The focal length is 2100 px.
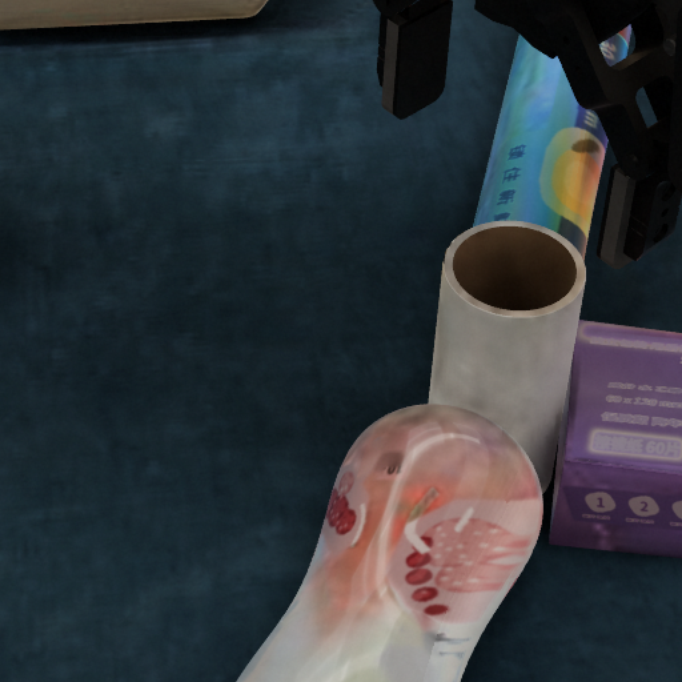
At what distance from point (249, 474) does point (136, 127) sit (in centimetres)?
19.8

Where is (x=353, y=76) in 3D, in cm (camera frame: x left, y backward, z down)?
(-0.5, -90.3, -11.4)

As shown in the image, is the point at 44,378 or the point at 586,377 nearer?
the point at 586,377

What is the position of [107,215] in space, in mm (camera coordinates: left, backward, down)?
(93, -835, -50)

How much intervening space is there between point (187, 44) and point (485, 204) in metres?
0.19

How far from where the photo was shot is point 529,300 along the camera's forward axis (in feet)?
2.34

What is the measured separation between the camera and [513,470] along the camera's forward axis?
2.201 feet

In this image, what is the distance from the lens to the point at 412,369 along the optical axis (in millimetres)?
780

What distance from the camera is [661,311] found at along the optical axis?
0.81 metres

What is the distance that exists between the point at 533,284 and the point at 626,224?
0.330 ft

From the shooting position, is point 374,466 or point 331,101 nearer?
point 374,466

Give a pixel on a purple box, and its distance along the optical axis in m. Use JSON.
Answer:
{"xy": [658, 448], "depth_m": 0.697}

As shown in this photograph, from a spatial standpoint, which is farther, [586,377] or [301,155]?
[301,155]

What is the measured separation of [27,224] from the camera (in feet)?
2.72

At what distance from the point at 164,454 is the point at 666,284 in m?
0.21

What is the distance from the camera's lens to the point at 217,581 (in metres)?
0.71

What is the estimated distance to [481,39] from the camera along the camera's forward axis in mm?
925

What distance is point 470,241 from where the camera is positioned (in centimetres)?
69.1
